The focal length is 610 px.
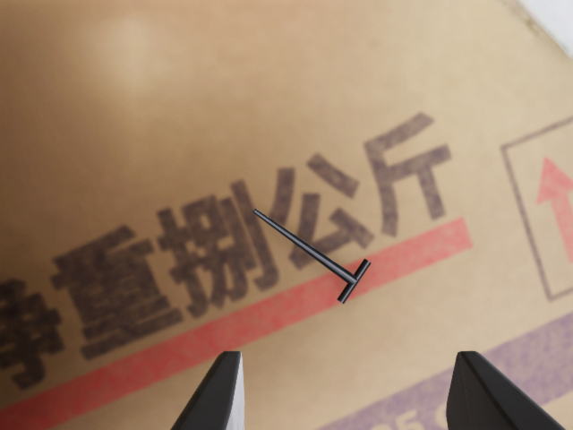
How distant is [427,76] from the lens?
1.141 ft

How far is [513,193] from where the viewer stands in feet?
1.20

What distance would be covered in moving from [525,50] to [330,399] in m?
0.23

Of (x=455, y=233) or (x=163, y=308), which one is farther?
(x=455, y=233)

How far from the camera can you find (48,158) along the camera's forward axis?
0.32 meters

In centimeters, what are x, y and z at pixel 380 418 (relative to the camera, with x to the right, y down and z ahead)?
(5.6, 12.0, 36.3)

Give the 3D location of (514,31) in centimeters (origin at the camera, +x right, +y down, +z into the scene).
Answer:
(13.2, -10.6, 35.5)

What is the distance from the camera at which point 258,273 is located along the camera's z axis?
1.118 feet

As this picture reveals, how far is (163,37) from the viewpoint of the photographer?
319mm

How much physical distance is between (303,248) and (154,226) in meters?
0.08

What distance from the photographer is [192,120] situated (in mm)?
326

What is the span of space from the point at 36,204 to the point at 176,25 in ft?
0.39

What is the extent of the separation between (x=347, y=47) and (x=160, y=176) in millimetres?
124

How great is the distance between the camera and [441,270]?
0.36 metres

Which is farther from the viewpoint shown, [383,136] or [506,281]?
[506,281]

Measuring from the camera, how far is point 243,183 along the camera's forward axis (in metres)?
0.34

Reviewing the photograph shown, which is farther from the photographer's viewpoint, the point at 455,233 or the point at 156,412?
the point at 455,233

